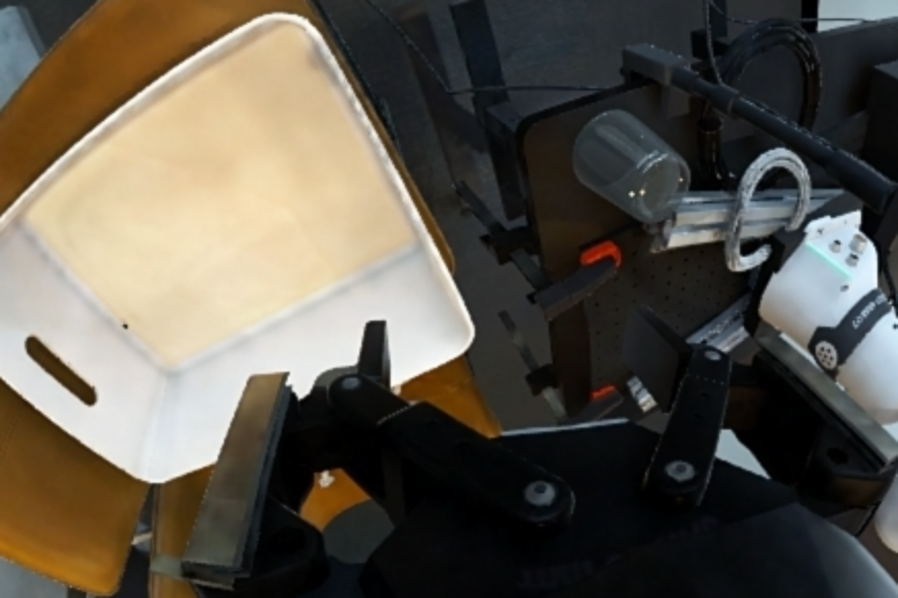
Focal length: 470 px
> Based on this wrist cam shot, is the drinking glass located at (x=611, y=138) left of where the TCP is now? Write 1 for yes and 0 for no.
0
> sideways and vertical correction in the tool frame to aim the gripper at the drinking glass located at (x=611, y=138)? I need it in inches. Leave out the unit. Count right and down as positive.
[4.7, -2.4]
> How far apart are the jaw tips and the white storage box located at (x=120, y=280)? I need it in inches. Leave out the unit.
17.5
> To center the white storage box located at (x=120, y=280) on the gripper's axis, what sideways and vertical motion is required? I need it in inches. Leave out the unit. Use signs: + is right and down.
[-13.8, 3.0]
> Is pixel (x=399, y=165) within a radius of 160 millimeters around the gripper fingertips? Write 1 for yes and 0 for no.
0
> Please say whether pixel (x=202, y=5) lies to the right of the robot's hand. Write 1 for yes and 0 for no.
0
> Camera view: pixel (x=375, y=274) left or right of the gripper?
left
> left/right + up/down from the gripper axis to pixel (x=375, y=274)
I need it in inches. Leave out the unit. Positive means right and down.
[-3.0, 3.6]
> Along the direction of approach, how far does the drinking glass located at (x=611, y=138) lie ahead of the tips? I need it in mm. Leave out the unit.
198
